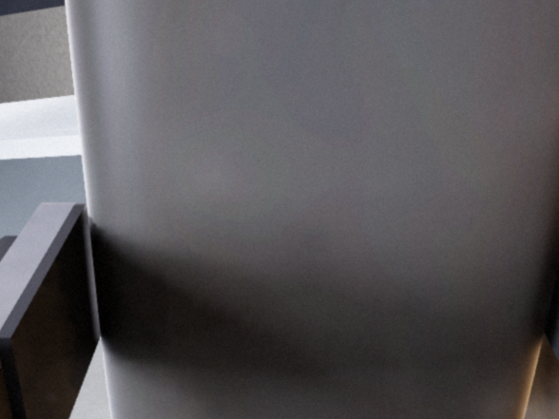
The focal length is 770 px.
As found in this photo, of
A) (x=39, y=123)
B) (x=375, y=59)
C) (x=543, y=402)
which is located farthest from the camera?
(x=39, y=123)

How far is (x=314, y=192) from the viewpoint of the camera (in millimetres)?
98

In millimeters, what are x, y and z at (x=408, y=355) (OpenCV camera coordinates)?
(18, 21, 109)

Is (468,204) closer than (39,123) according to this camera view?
Yes

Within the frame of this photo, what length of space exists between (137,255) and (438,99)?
0.147ft

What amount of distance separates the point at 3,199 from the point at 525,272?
57.0cm

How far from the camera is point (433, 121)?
3.70 inches

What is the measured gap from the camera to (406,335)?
0.107m

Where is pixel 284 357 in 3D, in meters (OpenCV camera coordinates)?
(0.001, 0.021, 0.110)

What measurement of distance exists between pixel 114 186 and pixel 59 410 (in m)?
0.030

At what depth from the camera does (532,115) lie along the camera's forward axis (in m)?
0.094

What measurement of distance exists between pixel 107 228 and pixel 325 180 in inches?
1.21

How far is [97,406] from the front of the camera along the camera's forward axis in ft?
5.838

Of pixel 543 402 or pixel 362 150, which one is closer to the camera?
pixel 362 150

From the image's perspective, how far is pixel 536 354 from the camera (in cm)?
11.5

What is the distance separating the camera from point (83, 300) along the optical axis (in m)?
0.110

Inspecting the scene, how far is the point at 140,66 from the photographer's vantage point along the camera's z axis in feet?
0.308

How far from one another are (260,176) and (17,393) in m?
0.038

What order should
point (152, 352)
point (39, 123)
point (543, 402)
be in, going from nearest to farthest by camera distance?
point (152, 352)
point (543, 402)
point (39, 123)

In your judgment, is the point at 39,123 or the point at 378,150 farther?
the point at 39,123

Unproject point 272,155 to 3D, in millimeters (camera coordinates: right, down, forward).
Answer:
(-1, -7, 97)

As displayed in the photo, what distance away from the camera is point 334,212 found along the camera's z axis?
0.099 m
